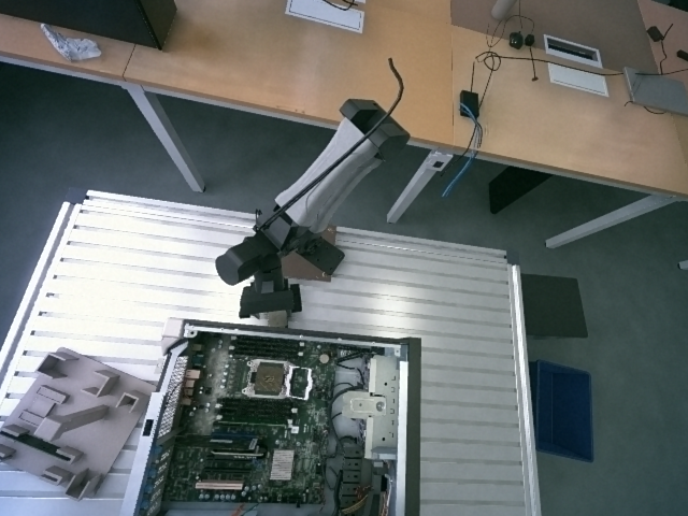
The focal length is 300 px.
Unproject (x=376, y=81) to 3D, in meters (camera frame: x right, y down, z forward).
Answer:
(0.120, -0.634, 1.066)

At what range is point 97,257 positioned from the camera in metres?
0.704

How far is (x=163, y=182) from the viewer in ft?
5.307

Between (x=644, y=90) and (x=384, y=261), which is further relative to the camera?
(x=644, y=90)

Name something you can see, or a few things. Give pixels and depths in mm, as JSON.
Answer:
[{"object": "laptop", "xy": [663, 89], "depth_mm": 1302}, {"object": "graphics card", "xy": [245, 449], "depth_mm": 550}, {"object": "green memory module", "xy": [49, 448], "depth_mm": 576}, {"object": "crumpled scrap", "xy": [68, 51], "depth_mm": 885}, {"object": "parts holder tray", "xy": [79, 420], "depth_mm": 541}]

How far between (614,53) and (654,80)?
8.43 inches

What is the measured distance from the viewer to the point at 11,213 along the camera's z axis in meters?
1.462

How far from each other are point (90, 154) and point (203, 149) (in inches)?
21.38

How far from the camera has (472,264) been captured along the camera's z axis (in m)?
0.835

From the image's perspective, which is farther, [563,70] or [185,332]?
[563,70]

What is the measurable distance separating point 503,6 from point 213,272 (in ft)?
5.069

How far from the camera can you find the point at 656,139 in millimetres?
1222

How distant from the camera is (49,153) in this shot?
1.570 m

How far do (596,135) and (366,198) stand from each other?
3.561 feet

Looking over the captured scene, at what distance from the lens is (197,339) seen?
649mm

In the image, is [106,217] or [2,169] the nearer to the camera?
[106,217]

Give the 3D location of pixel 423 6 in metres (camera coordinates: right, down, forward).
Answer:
(0.329, -1.037, 1.220)

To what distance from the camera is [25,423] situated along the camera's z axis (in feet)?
1.955
